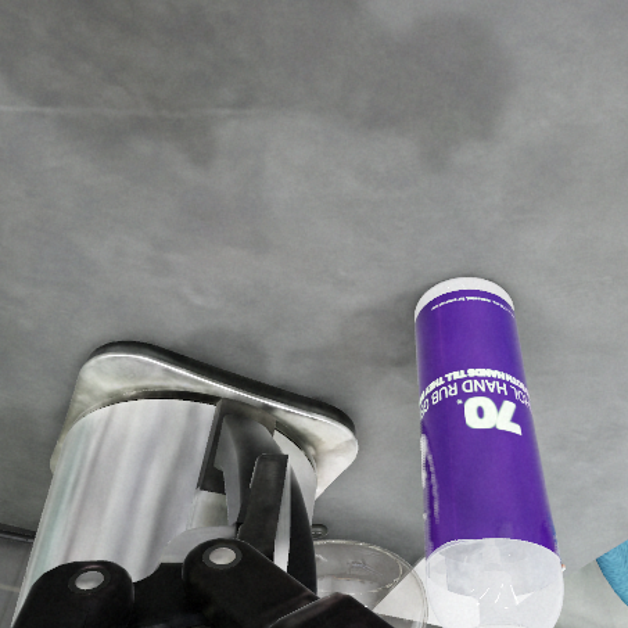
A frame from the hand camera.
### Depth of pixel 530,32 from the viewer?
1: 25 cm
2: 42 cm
1

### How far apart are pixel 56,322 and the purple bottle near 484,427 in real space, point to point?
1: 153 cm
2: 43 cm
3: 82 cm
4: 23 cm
4

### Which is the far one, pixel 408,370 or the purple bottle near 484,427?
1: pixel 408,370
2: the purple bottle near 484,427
1

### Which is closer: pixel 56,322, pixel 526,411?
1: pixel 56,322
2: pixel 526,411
2

